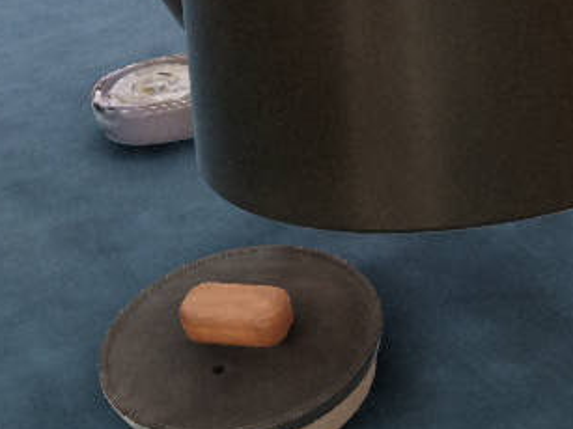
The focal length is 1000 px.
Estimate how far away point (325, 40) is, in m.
0.131
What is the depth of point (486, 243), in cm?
24.5
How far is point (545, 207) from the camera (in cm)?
13.5
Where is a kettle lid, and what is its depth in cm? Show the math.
Location: (200, 359)
Opposite edges: (110, 403), (382, 312)
Size in the image = √((382 - 110)² + (403 - 312)²) = 287 px
True size ≈ 5.6 cm
Distance = focal length × true size / size in the image = 1000 × 5.6 / 287 = 19.5 cm
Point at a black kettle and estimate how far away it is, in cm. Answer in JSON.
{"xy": [370, 77], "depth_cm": 13.0}
